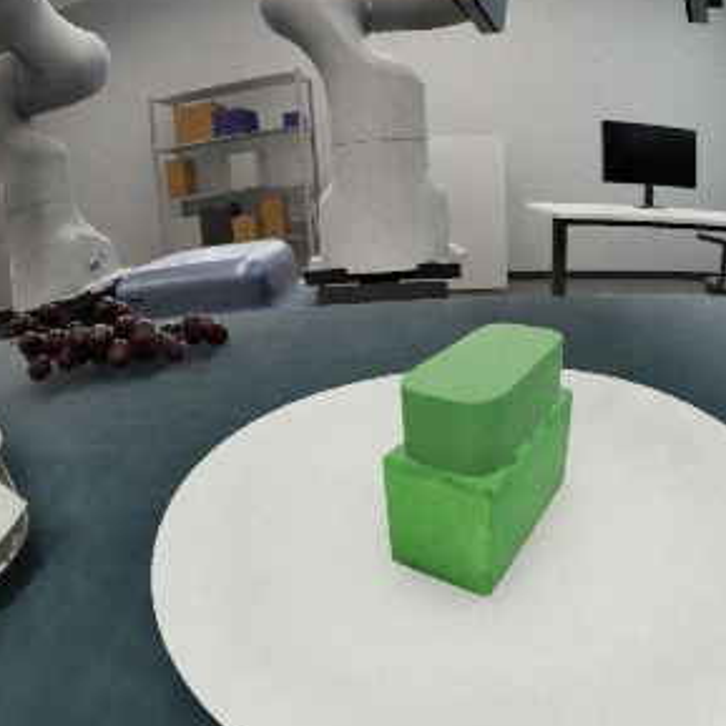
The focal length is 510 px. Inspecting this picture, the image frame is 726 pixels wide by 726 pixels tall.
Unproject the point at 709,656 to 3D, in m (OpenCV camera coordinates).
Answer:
(0.076, 0.066, 0.080)

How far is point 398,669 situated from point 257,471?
0.10 metres

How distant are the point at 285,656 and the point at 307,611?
0.02 metres

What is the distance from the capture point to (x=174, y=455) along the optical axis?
219 millimetres

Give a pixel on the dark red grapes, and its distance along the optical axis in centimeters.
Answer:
(69, 350), 31.5 centimeters

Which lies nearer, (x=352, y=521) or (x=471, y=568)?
(x=471, y=568)

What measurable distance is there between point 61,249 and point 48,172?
0.11 m

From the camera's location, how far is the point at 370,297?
1.765 ft

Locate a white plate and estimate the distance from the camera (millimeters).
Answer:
(428, 694), 94 millimeters

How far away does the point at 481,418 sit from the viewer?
11.0cm

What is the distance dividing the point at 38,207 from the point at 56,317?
388 millimetres

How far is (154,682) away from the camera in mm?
106

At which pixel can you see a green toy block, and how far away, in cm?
(460, 418), 11.1 cm

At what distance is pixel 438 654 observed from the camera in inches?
4.19

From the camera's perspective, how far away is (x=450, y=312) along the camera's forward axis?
1.296 feet

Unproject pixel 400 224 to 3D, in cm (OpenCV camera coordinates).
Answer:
(3.8, -14.6, 51.8)

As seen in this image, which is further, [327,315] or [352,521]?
[327,315]

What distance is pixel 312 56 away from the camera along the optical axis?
0.49m

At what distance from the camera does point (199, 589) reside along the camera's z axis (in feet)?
0.40

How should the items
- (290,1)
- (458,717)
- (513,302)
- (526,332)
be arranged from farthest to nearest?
(290,1) > (513,302) > (526,332) > (458,717)
